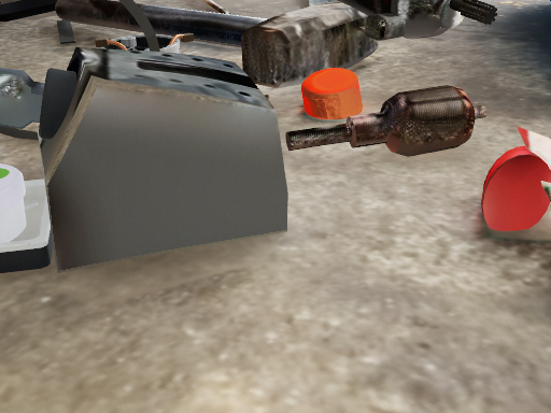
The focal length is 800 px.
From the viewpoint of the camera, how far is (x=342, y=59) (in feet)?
1.893

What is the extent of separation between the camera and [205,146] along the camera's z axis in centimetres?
32.3

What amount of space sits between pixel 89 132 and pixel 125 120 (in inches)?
0.56

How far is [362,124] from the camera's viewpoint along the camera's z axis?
415 millimetres

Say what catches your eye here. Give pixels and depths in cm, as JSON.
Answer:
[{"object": "dark grey strip", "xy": [62, 29], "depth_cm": 74.7}, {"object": "orange bottle cap", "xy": [342, 91], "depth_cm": 48.8}, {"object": "dark grey cable", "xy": [146, 29], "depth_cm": 40.8}, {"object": "soldering iron stand", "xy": [153, 172], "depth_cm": 32.1}, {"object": "red cap", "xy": [507, 201], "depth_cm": 34.2}, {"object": "motor armature", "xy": [425, 133], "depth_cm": 41.2}]

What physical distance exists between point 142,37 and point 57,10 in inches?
9.16

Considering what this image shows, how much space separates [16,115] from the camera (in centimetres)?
32.5

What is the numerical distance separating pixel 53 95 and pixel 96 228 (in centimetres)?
5.7

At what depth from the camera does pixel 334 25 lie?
56.0 centimetres

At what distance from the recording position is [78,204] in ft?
1.036

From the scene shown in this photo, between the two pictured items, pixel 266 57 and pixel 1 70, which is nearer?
pixel 1 70

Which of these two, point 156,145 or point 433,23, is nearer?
point 156,145

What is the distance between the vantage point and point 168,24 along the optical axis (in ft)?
2.179

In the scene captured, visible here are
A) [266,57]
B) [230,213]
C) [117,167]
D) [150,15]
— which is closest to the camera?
[117,167]

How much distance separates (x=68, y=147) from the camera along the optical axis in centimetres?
30.2

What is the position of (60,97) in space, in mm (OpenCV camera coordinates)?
(-87, -44, 324)

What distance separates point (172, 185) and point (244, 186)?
31 millimetres

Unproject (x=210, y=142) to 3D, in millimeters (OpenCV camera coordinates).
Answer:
(-26, -26, 323)
